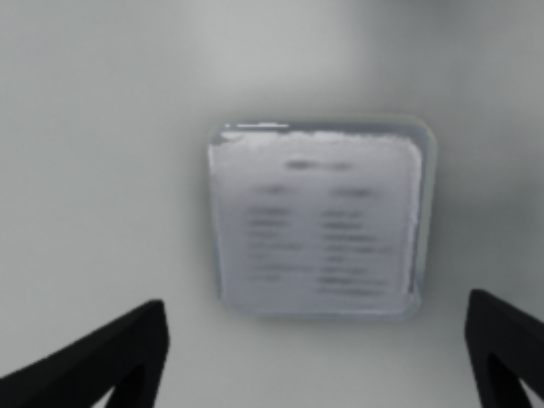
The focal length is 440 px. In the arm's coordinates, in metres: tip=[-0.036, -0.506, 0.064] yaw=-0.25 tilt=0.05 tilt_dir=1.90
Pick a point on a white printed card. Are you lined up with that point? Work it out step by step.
White printed card: pixel (297, 214)
Going straight down, the gripper lands at: (321, 243)
Offset right in the image ~ -0.008 m
Offset up in the image ~ 0.010 m
Image right, in the arm's axes = (cos(yaw), sin(yaw)) = (cos(-0.25), sin(-0.25)) = (0.969, -0.247)
Image up, in the arm's axes = (-sin(yaw), cos(yaw)) = (0.247, 0.969)
Move = offset right * image right + offset up * image up = -0.008 * (0.969, -0.247) + 0.010 * (0.247, 0.969) = (-0.005, 0.012) m
Goal = tip + move = (-0.036, -0.506) + (-0.005, 0.012) = (-0.041, -0.494) m
Distance to move = sqrt((-0.005)**2 + 0.012**2) = 0.013 m
Lined up (within 0.02 m)? 0.013 < 0.02, so yes
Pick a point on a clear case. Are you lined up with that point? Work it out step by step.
Clear case: pixel (428, 143)
Going straight down, the gripper lands at: (321, 243)
Offset right in the image ~ 0.032 m
Offset up in the image ~ 0.033 m
Image right, in the arm's axes = (cos(yaw), sin(yaw)) = (cos(-0.25), sin(-0.25)) = (0.969, -0.247)
Image up, in the arm's axes = (-sin(yaw), cos(yaw)) = (0.247, 0.969)
Move = offset right * image right + offset up * image up = 0.032 * (0.969, -0.247) + 0.033 * (0.247, 0.969) = (0.039, 0.024) m
Goal = tip + move = (-0.036, -0.506) + (0.039, 0.024) = (0.003, -0.482) m
Distance to move = sqrt(0.039**2 + 0.024**2) = 0.046 m
Lined up (within 0.02 m)? 0.046 >= 0.02, so no
